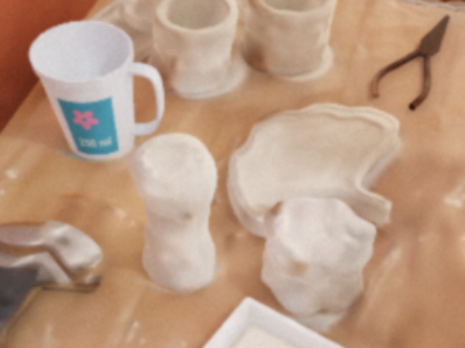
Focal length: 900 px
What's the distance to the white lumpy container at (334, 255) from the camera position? 0.619 m
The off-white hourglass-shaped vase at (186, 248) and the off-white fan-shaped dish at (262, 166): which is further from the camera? The off-white fan-shaped dish
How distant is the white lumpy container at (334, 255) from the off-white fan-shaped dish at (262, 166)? 0.147 m
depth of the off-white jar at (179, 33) 0.794 m
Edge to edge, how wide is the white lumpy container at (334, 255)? 0.077 m
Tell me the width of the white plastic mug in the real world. 0.083 m
